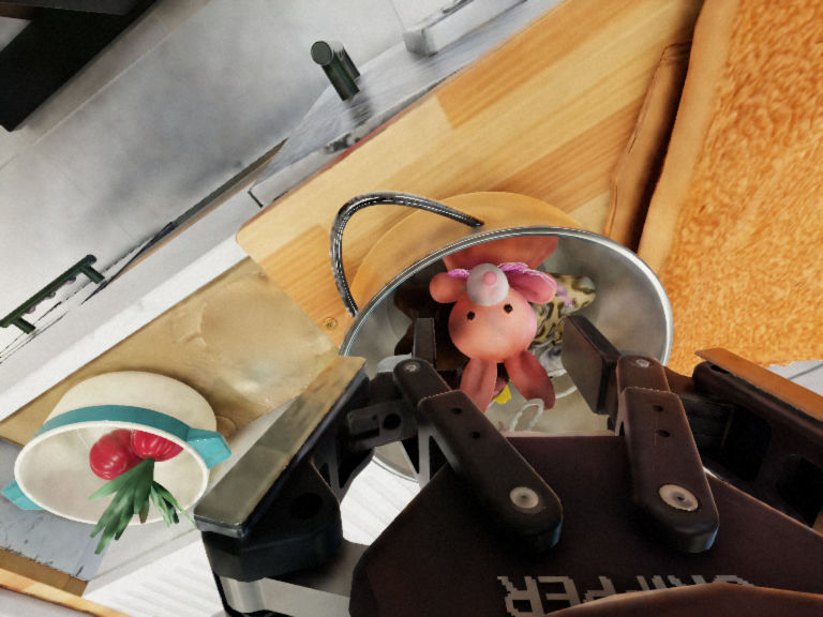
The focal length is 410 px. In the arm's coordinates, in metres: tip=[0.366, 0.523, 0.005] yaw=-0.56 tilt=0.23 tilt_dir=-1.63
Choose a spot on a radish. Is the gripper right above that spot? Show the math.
Radish: at (144, 442)
Spot straight below the gripper: (486, 308)
Gap right in the picture ≈ -0.239 m
Gap up in the picture ≈ -0.151 m
Picture right, in the arm's axes = (cos(yaw), sin(yaw)) = (cos(-0.56), sin(-0.56)) = (0.847, -0.531)
Picture up, in the arm's axes = (-sin(yaw), cos(yaw)) = (0.531, 0.847)
Move = gap right × picture right + gap up × picture up = -0.239 × (0.847, -0.531) + (-0.151) × (0.531, 0.847) = (-0.283, -0.001) m
Target = tip + move = (0.366, 0.523) + (-0.283, -0.001) = (0.083, 0.522) m
Distance to move = √((-0.283)² + (-0.001)²) = 0.283 m
Lined up (within 0.02 m)? 0.283 ≥ 0.02, so no
